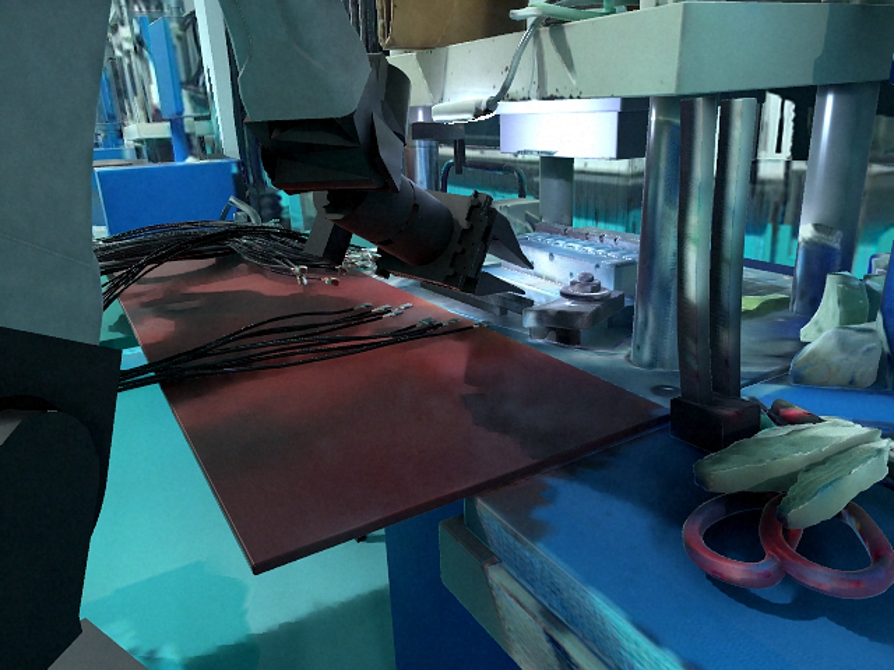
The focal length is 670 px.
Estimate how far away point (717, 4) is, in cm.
38.8
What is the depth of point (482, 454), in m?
0.37
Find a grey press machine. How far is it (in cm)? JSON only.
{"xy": [646, 55], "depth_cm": 40.7}
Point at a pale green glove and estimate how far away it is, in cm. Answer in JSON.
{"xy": [827, 483], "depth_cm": 26.7}
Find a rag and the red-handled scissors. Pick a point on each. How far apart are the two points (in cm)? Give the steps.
Rag: at (829, 359), depth ≈ 45.0 cm
Red-handled scissors: at (697, 522), depth ≈ 29.3 cm
Gap in the image plane ≈ 16.1 cm
Depth gap = 45.0 - 29.3 = 15.7 cm
Distance = √(gap in the image plane² + depth gap²) = √(16.1² + 15.7²) = 22.5 cm
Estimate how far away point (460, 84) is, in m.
0.59
